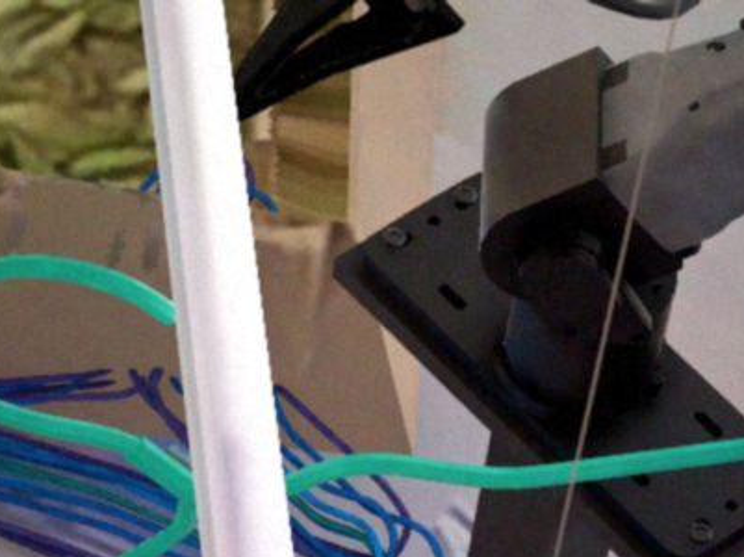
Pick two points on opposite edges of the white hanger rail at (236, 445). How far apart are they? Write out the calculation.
Real span ≈ 2.0 cm
Opposite edges: (191, 451), (278, 440)
Apparent span = sqrt((278 - 191)^2 + (451 - 440)^2) = 88 px
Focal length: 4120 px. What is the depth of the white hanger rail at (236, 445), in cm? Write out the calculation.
Depth = focal length * real span / apparent span = 4120 * 2.0 / 88 = 93.6 cm
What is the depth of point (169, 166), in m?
1.010
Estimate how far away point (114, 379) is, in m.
2.863
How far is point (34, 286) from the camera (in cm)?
276.4
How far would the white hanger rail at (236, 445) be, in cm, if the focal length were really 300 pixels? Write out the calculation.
Depth = focal length * real span / apparent span = 300 * 2.0 / 88 = 6.8 cm
